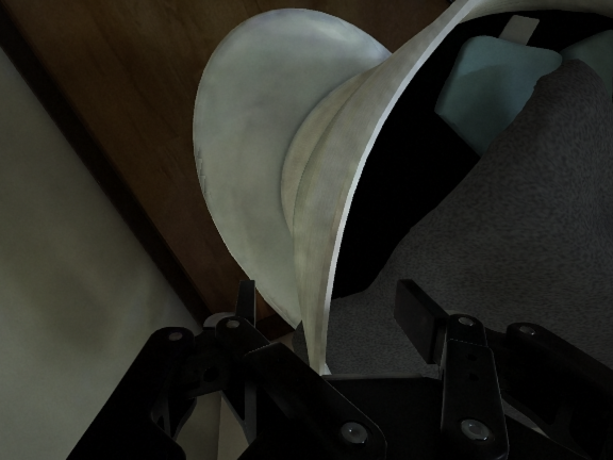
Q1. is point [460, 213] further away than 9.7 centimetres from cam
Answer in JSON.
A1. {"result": true}

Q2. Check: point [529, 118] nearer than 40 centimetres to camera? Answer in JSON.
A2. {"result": true}

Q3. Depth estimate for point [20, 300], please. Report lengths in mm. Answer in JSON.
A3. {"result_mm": 429}

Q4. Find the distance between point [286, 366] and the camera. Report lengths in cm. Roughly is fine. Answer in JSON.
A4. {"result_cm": 9}

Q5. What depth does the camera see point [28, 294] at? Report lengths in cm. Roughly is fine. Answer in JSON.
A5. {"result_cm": 44}

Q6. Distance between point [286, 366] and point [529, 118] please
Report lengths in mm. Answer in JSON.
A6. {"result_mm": 196}

